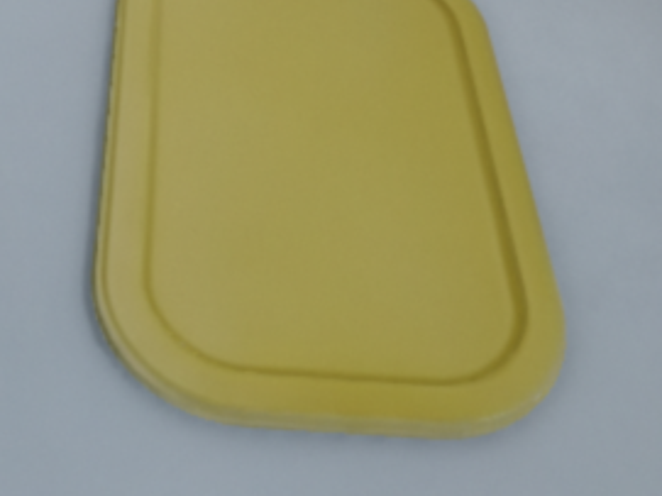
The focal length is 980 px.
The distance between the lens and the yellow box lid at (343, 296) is 34 cm.
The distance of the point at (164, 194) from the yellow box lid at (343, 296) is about 7 cm.
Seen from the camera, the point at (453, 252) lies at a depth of 36 cm.
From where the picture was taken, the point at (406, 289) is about 35 cm away.
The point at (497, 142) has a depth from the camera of 40 cm.
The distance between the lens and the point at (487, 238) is 37 cm.
